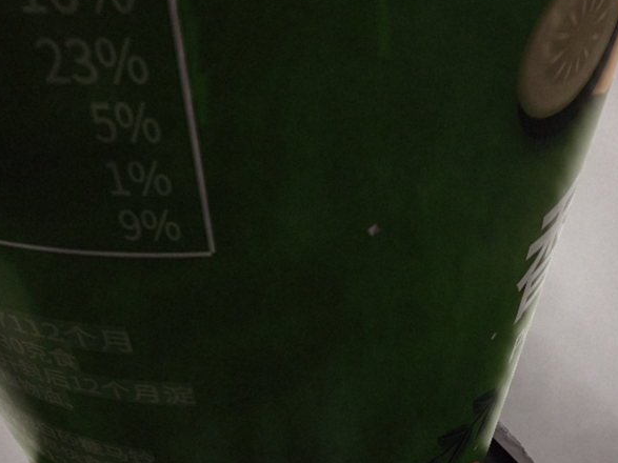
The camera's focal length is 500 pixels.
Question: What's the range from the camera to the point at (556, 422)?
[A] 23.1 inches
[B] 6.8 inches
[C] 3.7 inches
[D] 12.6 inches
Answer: B

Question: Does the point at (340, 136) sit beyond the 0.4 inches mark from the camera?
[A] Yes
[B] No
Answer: A

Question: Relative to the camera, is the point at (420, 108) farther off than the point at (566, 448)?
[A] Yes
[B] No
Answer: B

